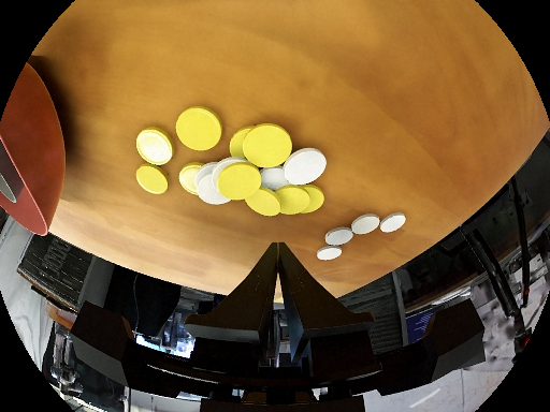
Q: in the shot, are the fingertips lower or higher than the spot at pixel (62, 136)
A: lower
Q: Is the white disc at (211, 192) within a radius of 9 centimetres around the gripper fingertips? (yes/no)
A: yes
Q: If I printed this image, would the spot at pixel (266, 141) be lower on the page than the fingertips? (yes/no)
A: no
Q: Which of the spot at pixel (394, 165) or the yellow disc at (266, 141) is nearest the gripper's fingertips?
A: the yellow disc at (266, 141)
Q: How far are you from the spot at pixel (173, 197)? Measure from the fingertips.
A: 9.4 centimetres
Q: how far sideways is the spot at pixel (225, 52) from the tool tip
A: left 2.7 centimetres
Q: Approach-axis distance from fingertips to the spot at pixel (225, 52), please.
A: 1.0 centimetres
